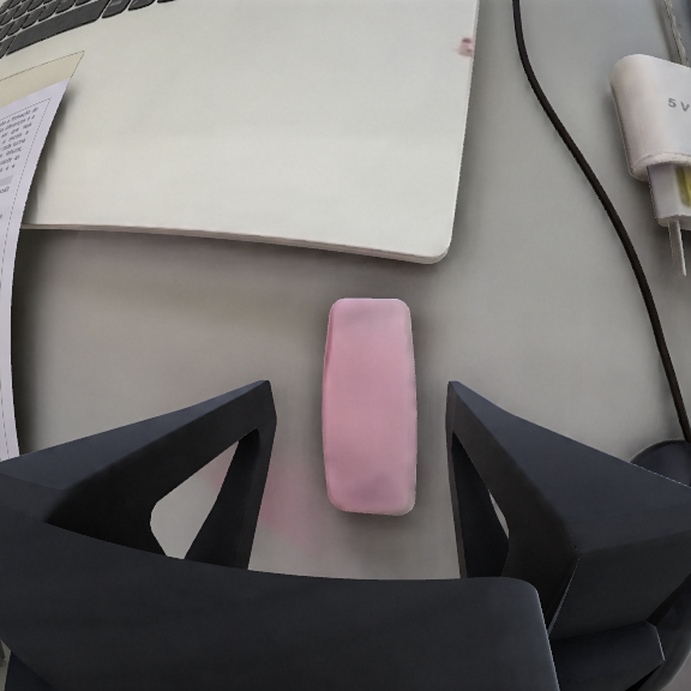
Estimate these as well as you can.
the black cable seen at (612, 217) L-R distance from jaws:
0.085 m to the right
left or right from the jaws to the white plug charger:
right
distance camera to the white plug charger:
0.106 m
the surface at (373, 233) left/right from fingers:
0.004 m to the right
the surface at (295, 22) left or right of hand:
left
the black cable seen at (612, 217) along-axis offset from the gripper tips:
0.041 m
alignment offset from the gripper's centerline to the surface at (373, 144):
0.003 m to the right; 0.066 m up
